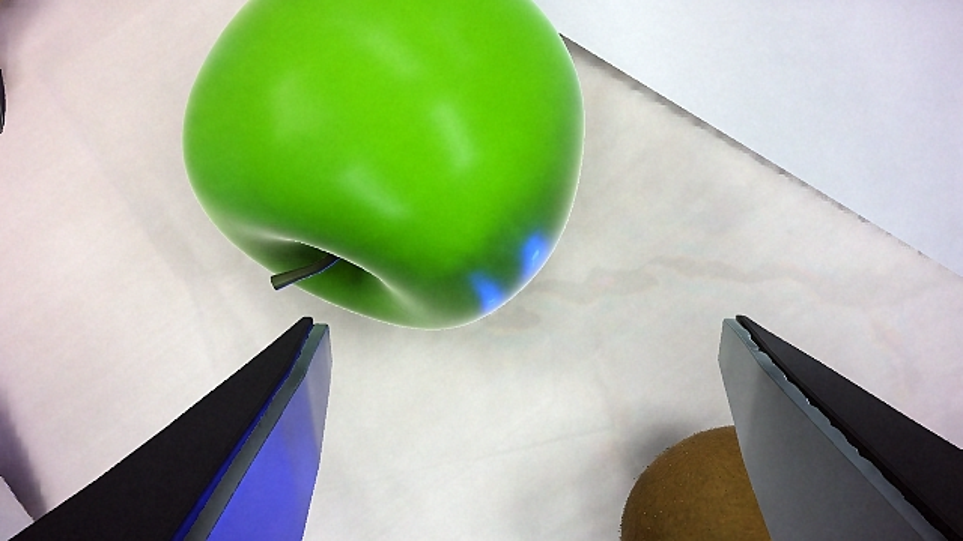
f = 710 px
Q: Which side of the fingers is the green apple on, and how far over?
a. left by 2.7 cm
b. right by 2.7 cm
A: a. left by 2.7 cm
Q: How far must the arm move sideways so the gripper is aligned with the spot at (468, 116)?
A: left by 0.6 cm
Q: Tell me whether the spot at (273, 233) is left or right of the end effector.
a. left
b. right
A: a. left
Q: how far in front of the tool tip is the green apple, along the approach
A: 2.0 cm
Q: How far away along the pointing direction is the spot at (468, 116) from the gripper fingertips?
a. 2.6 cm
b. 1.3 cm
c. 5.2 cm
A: a. 2.6 cm
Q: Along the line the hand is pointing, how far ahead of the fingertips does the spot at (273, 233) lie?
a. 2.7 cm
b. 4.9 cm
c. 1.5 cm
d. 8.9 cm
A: a. 2.7 cm
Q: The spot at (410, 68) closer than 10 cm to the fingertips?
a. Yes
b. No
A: a. Yes
